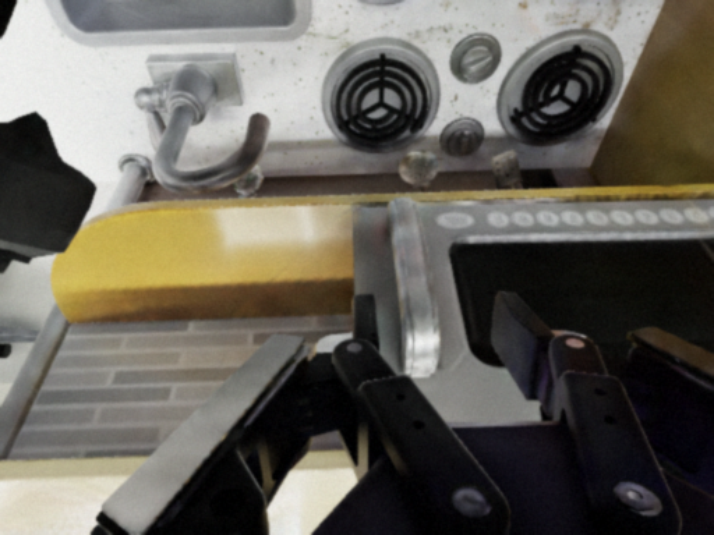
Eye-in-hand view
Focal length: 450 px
Can you see whether the spot at (265,144) or the tap lever at (149,102) is farther from the camera?
=> The tap lever at (149,102).
Estimate the true distance between the hob knob at (465,140) and the tap lever at (149,102).
=> 35 cm.
I'd like to know which is nearer the camera: the tap spout at (162,165) or the hob knob at (465,140).
=> The tap spout.
Can you measure the spot at (103,453) to the tap spout at (162,165)?
=> 23 cm.
Relative to the spot at (103,453), how far back does the spot at (272,6) sit?
=> 15 cm.
Who's closer to the camera, the spot at (60,277) or the spot at (315,509)?
=> The spot at (315,509).
